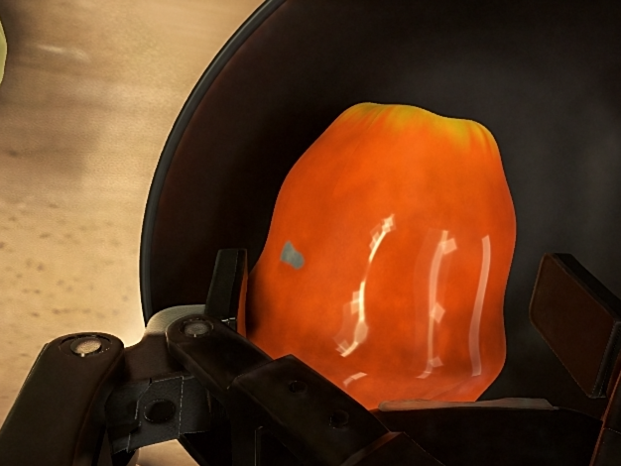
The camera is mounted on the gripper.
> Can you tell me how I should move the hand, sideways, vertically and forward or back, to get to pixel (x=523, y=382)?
right by 5.5 cm; down by 5.3 cm; forward by 0.9 cm
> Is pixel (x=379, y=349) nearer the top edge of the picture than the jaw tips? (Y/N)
N
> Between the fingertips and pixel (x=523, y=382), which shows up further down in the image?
pixel (x=523, y=382)
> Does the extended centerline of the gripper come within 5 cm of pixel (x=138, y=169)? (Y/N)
N
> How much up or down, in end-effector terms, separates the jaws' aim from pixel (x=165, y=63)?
up by 5.4 cm
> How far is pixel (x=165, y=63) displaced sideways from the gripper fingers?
left by 6.2 cm
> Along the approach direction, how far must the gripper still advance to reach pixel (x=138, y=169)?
3.1 cm
